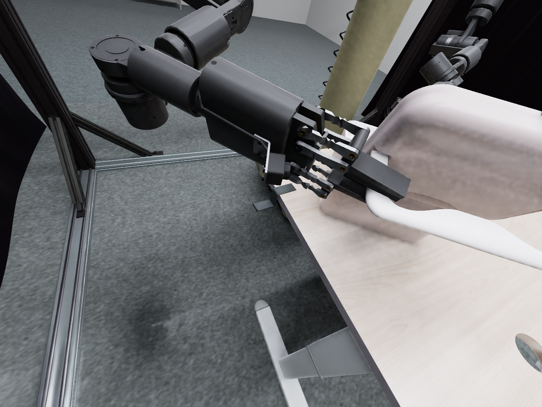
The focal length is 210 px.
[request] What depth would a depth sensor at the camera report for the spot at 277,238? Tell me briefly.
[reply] Roughly 1.107m from the viewpoint.
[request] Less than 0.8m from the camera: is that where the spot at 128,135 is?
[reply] no
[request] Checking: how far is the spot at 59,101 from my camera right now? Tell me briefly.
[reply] Around 0.899m.
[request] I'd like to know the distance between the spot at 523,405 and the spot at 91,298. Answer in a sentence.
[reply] It's about 1.111m.
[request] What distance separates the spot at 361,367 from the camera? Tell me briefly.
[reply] About 0.329m from the camera.
